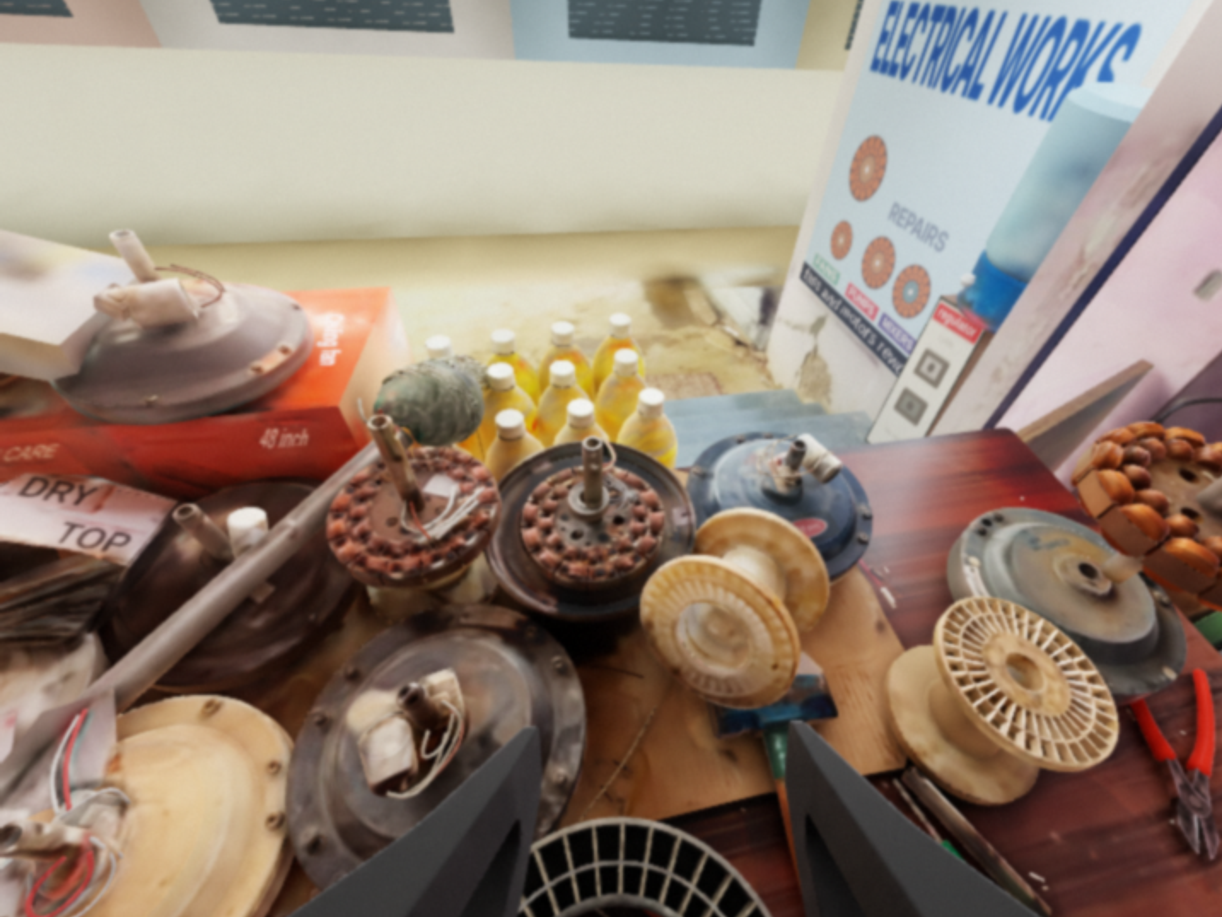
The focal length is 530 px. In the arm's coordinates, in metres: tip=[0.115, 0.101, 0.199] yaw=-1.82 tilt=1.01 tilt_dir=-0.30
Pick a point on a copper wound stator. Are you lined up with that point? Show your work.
Copper wound stator: pixel (1164, 492)
Spot straight below the gripper: (628, 858)
Error right in the image ≈ 0.295 m
Error up in the image ≈ 0.170 m
Image right, in the arm's axes = (cos(yaw), sin(yaw)) = (cos(-1.82), sin(-1.82)) = (-0.247, -0.969)
Image up, in the arm's axes = (-sin(yaw), cos(yaw)) = (0.969, -0.247)
Move = error right × image right + error up × image up = 0.295 × (-0.247, -0.969) + 0.170 × (0.969, -0.247) = (0.092, -0.328) m
Goal = tip + move = (0.115, 0.101) + (0.092, -0.328) = (0.207, -0.227) m
Length of the move = √(0.092² + (-0.328)²) = 0.341 m
Lined up (within 0.02 m)? 0.341 ≥ 0.02, so no
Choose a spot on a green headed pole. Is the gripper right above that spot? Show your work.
Green headed pole: pixel (253, 572)
Spot straight below the gripper: (628, 858)
Error right in the image ≈ -0.285 m
Error up in the image ≈ 0.166 m
Image right, in the arm's axes = (cos(yaw), sin(yaw)) = (cos(-1.82), sin(-1.82)) = (-0.247, -0.969)
Image up, in the arm's axes = (-sin(yaw), cos(yaw)) = (0.969, -0.247)
Move = error right × image right + error up × image up = -0.285 × (-0.247, -0.969) + 0.166 × (0.969, -0.247) = (0.231, 0.235) m
Goal = tip + move = (0.115, 0.101) + (0.231, 0.235) = (0.346, 0.336) m
Length of the move = √(0.231² + 0.235²) = 0.330 m
Lined up (within 0.02 m)? 0.330 ≥ 0.02, so no
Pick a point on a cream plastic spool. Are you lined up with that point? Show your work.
Cream plastic spool: pixel (715, 610)
Spot straight below the gripper: (628, 858)
Error right in the image ≈ 0.061 m
Error up in the image ≈ 0.162 m
Image right, in the arm's axes = (cos(yaw), sin(yaw)) = (cos(-1.82), sin(-1.82)) = (-0.247, -0.969)
Image up, in the arm's axes = (-sin(yaw), cos(yaw)) = (0.969, -0.247)
Move = error right × image right + error up × image up = 0.061 × (-0.247, -0.969) + 0.162 × (0.969, -0.247) = (0.142, -0.099) m
Goal = tip + move = (0.115, 0.101) + (0.142, -0.099) = (0.257, 0.002) m
Length of the move = √(0.142² + (-0.099)²) = 0.173 m
Lined up (within 0.02 m)? 0.173 ≥ 0.02, so no
